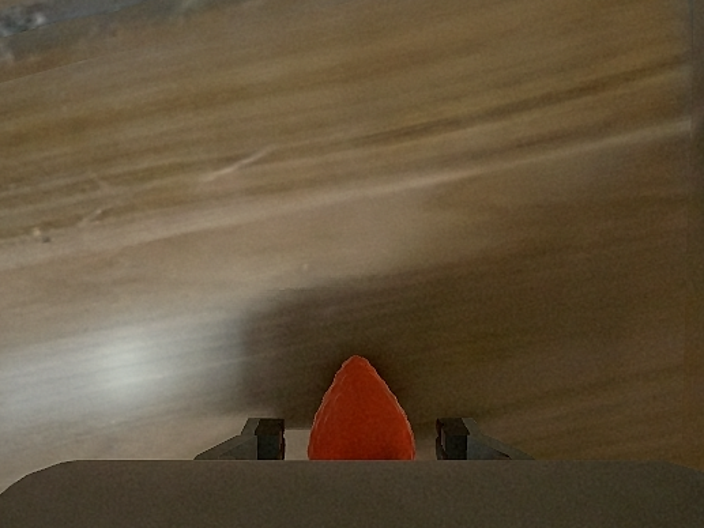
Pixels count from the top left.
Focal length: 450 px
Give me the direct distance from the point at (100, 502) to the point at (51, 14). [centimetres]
17.9 cm

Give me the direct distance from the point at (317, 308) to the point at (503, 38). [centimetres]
13.1 cm

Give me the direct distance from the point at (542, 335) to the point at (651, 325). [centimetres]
4.7 cm

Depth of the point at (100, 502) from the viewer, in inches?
4.5 in

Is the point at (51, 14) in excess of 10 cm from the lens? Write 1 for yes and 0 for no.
1

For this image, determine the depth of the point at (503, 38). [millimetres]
181 mm

